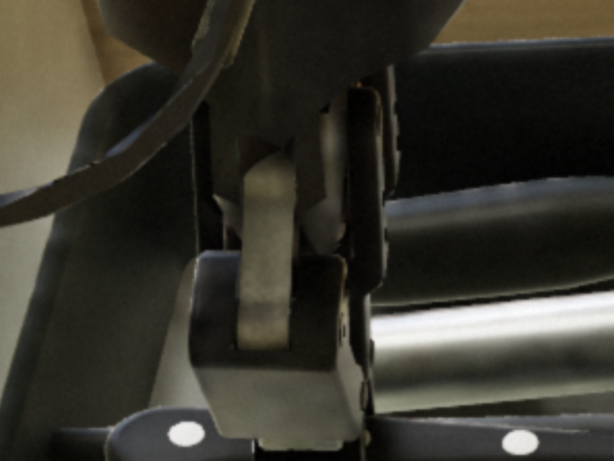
measured depth of the spot at pixel x=222, y=193: 36in
sensor-to-black handled sharpening steel at x=586, y=247 distance: 43in
the spot at pixel x=393, y=257 depth from viewpoint: 43in
3D distance between the spot at pixel x=443, y=120 and the black handled sharpening steel at x=586, y=247: 2in
